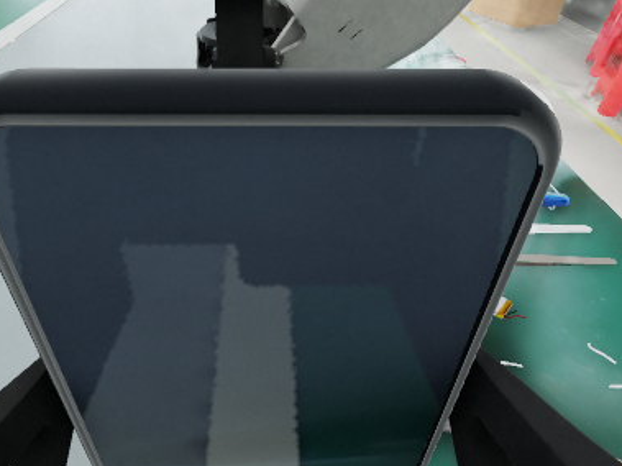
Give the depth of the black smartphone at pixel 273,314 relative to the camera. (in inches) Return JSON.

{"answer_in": 3.1}

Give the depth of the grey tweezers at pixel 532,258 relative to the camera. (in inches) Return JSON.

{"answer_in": 15.4}

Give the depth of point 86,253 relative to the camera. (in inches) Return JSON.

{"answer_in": 2.7}

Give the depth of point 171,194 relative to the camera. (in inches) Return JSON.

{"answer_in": 2.5}

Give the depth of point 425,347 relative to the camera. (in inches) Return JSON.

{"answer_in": 3.4}

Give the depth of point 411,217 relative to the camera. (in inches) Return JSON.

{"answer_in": 2.7}

